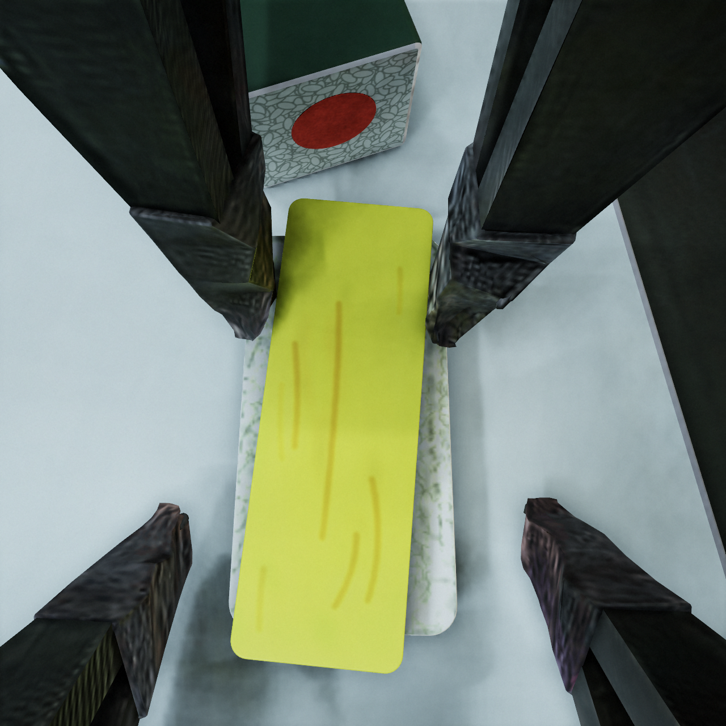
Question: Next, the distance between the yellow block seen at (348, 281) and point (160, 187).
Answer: Around 0.040 m, point to point.

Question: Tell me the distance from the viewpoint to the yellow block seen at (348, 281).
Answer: Somewhere near 0.114 m.

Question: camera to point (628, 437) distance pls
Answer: 0.144 m, roughly.

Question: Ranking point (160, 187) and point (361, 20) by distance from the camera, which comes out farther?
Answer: My answer is point (361, 20).

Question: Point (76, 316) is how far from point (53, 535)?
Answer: Estimated: 0.047 m.

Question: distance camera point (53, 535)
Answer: Its depth is about 0.138 m.

